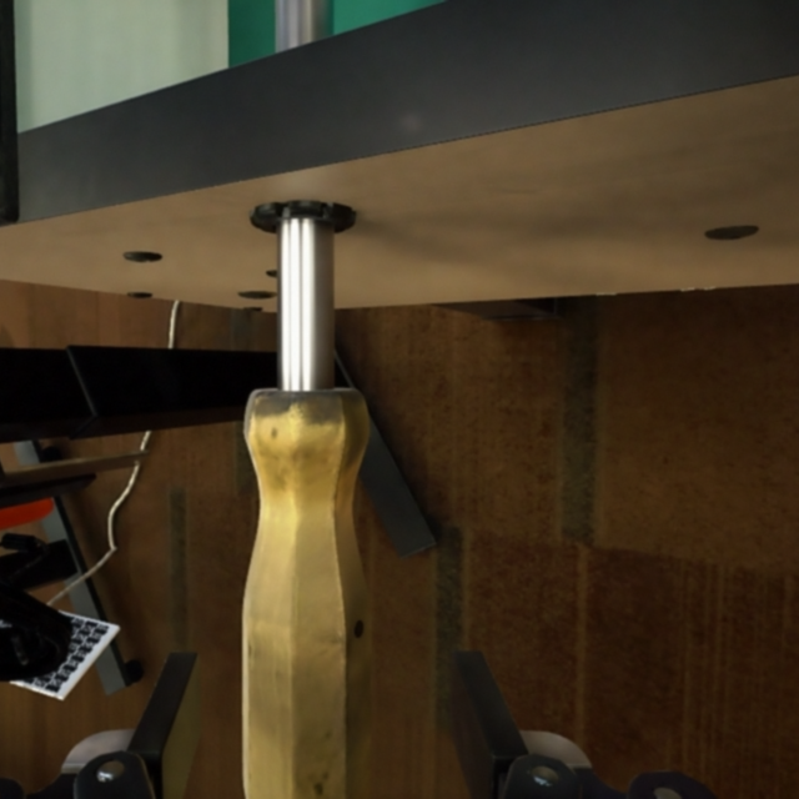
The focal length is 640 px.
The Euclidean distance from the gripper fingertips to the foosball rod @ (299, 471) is 5.2 cm.
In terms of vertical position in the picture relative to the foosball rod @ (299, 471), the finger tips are further down.
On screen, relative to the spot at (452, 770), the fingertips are higher.
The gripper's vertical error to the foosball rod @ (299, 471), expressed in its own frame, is 5.1 cm up.
